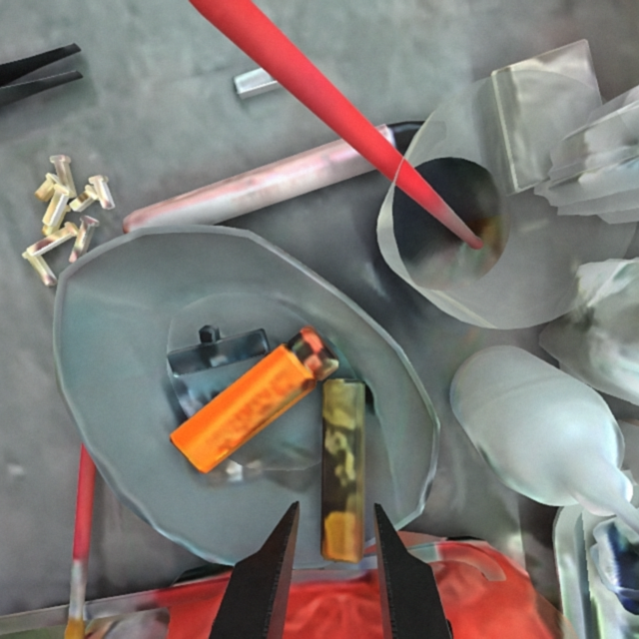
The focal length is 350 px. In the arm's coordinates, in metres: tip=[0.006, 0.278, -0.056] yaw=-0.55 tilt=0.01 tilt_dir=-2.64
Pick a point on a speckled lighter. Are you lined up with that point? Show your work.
Speckled lighter: pixel (335, 491)
Going straight down, the gripper lands at: (337, 478)
Error right in the image ≈ -0.001 m
Error up in the image ≈ -0.006 m
Image right, in the arm's axes = (cos(yaw), sin(yaw)) = (cos(-0.55), sin(-0.55)) = (0.853, -0.523)
Image up, in the arm's axes = (-sin(yaw), cos(yaw)) = (0.523, 0.853)
Move = error right × image right + error up × image up = -0.001 × (0.853, -0.523) + (-0.006) × (0.523, 0.853) = (-0.004, -0.005) m
Target = tip + move = (0.006, 0.278) + (-0.004, -0.005) = (0.002, 0.273) m
Distance to move = √((-0.004)² + (-0.005)²) = 0.006 m
Lined up (within 0.02 m)? 0.006 < 0.02, so yes
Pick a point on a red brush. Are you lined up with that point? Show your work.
Red brush: pixel (76, 592)
Going straight down, the gripper lands at: (337, 478)
Error right in the image ≈ -0.123 m
Error up in the image ≈ -0.062 m
Image right, in the arm's axes = (cos(yaw), sin(yaw)) = (cos(-0.55), sin(-0.55)) = (0.853, -0.523)
Image up, in the arm's axes = (-sin(yaw), cos(yaw)) = (0.523, 0.853)
Move = error right × image right + error up × image up = -0.123 × (0.853, -0.523) + (-0.062) × (0.523, 0.853) = (-0.137, 0.011) m
Target = tip + move = (0.006, 0.278) + (-0.137, 0.011) = (-0.131, 0.289) m
Distance to move = √((-0.137)² + 0.011²) = 0.137 m
Lined up (within 0.02 m)? 0.137 ≥ 0.02, so no
